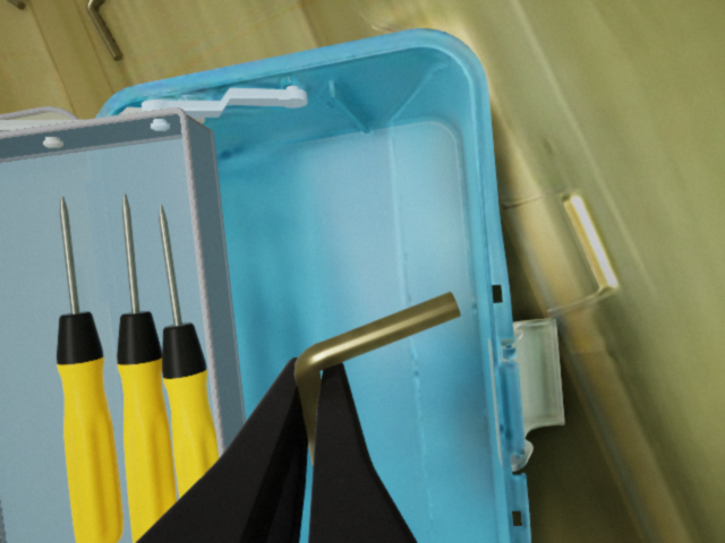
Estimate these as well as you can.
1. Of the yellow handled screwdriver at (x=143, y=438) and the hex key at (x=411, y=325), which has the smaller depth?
hex key
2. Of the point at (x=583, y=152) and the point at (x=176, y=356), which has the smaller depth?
point at (x=176, y=356)
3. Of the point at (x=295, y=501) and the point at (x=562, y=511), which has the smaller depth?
point at (x=295, y=501)
